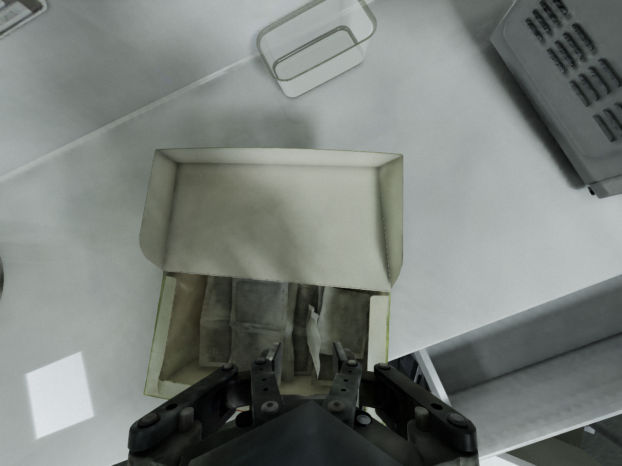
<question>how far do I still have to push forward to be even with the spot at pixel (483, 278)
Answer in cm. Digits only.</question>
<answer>13.2</answer>
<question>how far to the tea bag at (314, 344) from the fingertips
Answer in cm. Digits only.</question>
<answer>5.0</answer>
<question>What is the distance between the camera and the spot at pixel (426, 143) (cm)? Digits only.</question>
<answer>35.4</answer>
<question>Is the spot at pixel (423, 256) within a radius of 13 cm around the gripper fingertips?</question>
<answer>no</answer>
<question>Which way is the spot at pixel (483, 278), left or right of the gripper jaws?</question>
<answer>right</answer>
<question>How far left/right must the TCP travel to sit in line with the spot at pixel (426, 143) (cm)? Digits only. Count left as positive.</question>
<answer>-18.9</answer>
